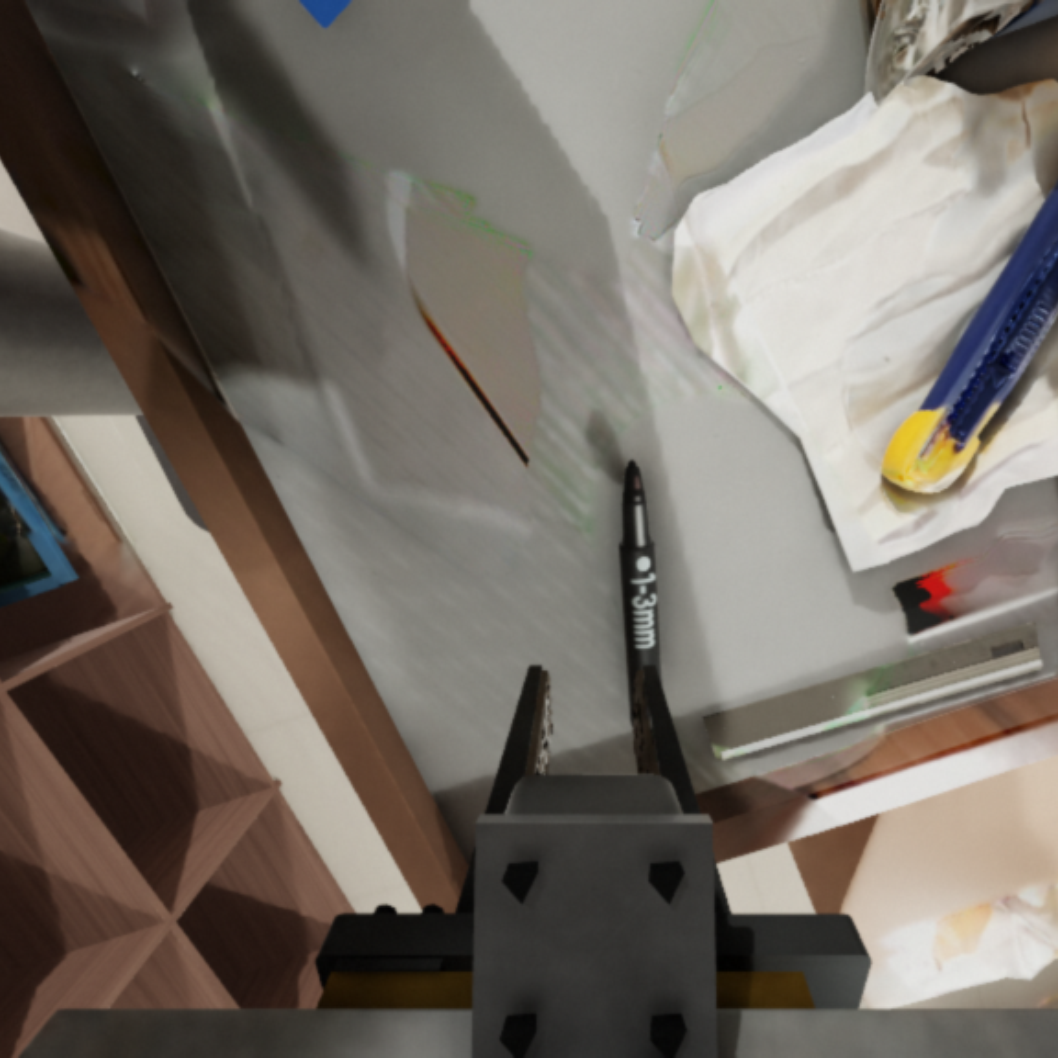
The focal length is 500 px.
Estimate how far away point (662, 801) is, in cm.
6.5
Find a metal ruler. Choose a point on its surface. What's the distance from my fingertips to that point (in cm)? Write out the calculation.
Where the fingertips would meet: at (592, 702), depth: about 16.1 cm
Metal ruler: at (763, 728), depth: about 24.4 cm
Forward = object depth - fingertip depth = 24.4 - 16.1 = 8.3 cm
Right of the fingertips: about 8.4 cm
Down from the fingertips: about 4.2 cm
Distance = sqrt(forward^2 + right^2 + down^2) = sqrt(8.3^2 + 8.4^2 + 4.2^2) = 12.5 cm
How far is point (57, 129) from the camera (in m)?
0.167
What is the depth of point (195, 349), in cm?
19.4
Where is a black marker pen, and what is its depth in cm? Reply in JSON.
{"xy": [640, 557], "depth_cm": 20.7}
